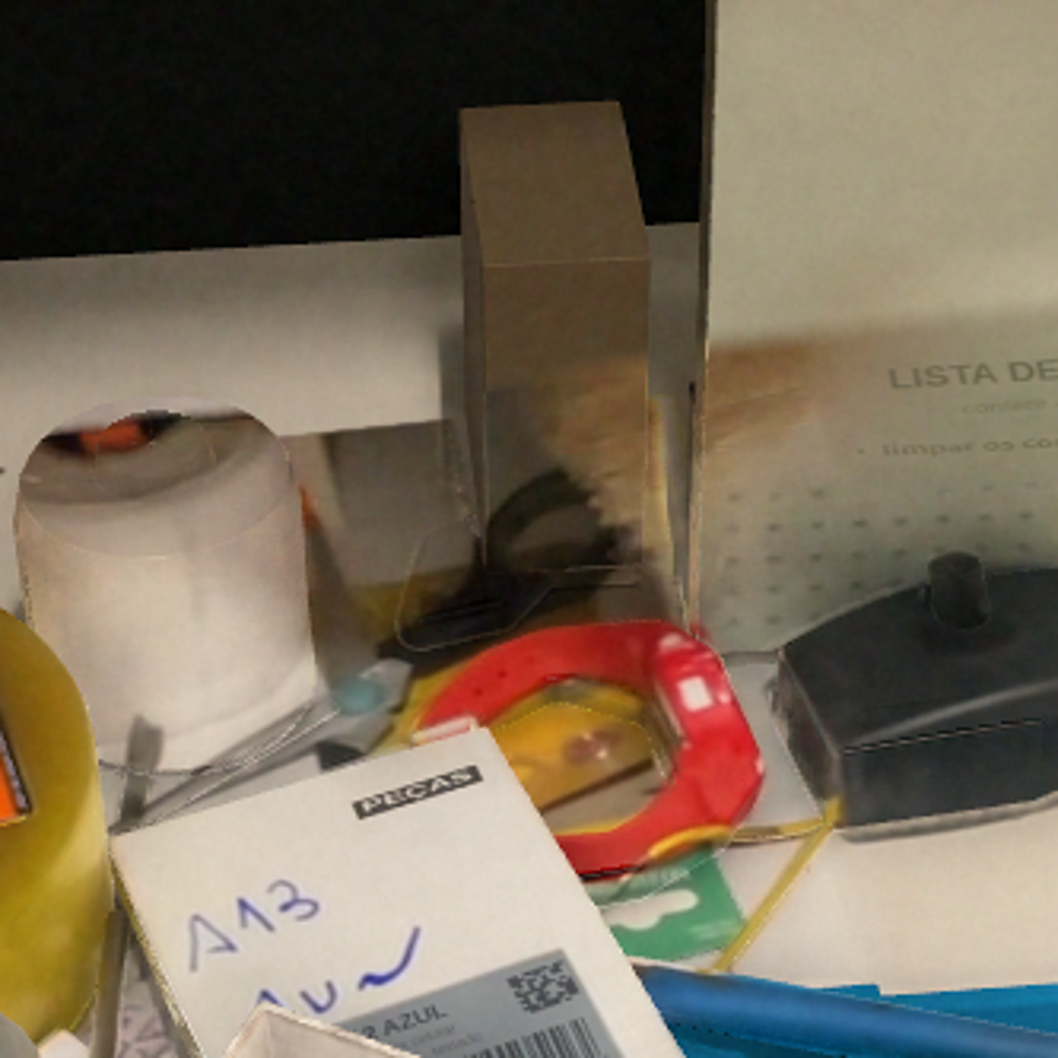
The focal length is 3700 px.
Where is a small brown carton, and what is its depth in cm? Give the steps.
Pixel: (544, 503)
Opposite edges: (556, 105), (556, 568)
Span in the image = 568 - 105 = 463 px
Physical span: about 9.8 cm
Distance from the camera = focal length * physical span / span in the image = 3700 * 9.8 / 463 = 78.3 cm
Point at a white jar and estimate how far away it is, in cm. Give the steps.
Pixel: (154, 563)
Opposite edges: (146, 397), (180, 772)
Span in the image = sqrt((180 - 146)^2 + (772 - 397)^2) = 377 px
Physical span: about 7.7 cm
Distance from the camera = focal length * physical span / span in the image = 3700 * 7.7 / 377 = 75.6 cm
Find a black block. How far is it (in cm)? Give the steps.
Pixel: (1021, 668)
Opposite edges: (917, 585), (1026, 801)
Span in the image = sqrt((1026 - 917)^2 + (801 - 585)^2) = 242 px
Physical span: about 5.2 cm
Distance from the camera = focal length * physical span / span in the image = 3700 * 5.2 / 242 = 79.5 cm
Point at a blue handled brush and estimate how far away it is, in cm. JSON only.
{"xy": [827, 1021], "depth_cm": 67.5}
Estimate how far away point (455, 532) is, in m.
0.801
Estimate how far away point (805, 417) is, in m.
0.757
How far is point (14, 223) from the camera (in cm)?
88.5
